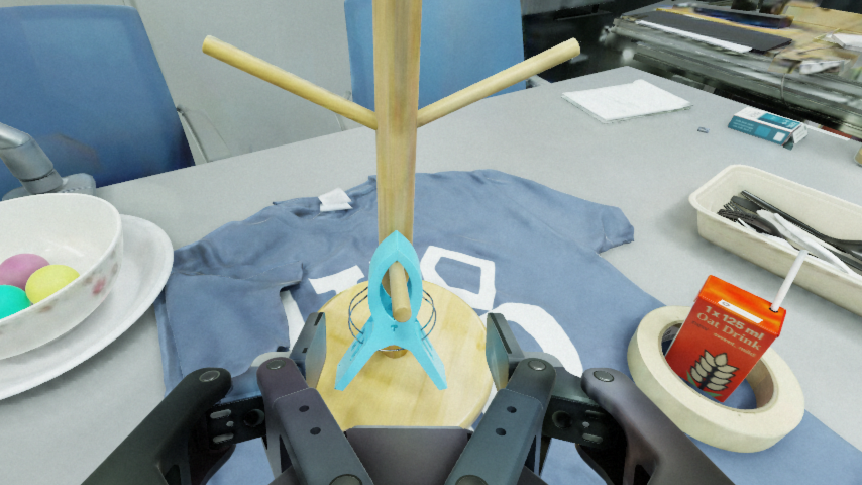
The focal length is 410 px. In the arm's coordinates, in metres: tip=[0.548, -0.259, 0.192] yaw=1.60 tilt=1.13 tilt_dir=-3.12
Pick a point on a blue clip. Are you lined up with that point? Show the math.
Blue clip: pixel (421, 348)
Spot straight below the gripper: (401, 476)
Gap right in the picture ≈ 0.012 m
Gap up in the picture ≈ 0.049 m
Picture right, in the arm's axes = (cos(yaw), sin(yaw)) = (cos(1.60), sin(1.60)) = (-0.029, 1.000)
Picture up, in the arm's axes = (-sin(yaw), cos(yaw)) = (-1.000, -0.029)
Move = gap right × picture right + gap up × picture up = 0.012 × (-0.029, 1.000) + 0.049 × (-1.000, -0.029) = (-0.049, 0.011) m
Target = tip + move = (0.548, -0.259) + (-0.049, 0.011) = (0.499, -0.248) m
Distance to move = √((-0.049)² + 0.011²) = 0.050 m
Lined up (within 0.02 m)? 0.050 ≥ 0.02, so no
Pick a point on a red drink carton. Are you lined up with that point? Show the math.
Red drink carton: pixel (730, 334)
Spot straight below the gripper: (401, 476)
Gap right in the picture ≈ 0.236 m
Gap up in the picture ≈ 0.069 m
Picture right, in the arm's axes = (cos(yaw), sin(yaw)) = (cos(1.60), sin(1.60)) = (-0.029, 1.000)
Picture up, in the arm's axes = (-sin(yaw), cos(yaw)) = (-1.000, -0.029)
Move = gap right × picture right + gap up × picture up = 0.236 × (-0.029, 1.000) + 0.069 × (-1.000, -0.029) = (-0.076, 0.234) m
Target = tip + move = (0.548, -0.259) + (-0.076, 0.234) = (0.472, -0.025) m
Distance to move = √((-0.076)² + 0.234²) = 0.246 m
Lined up (within 0.02 m)? 0.246 ≥ 0.02, so no
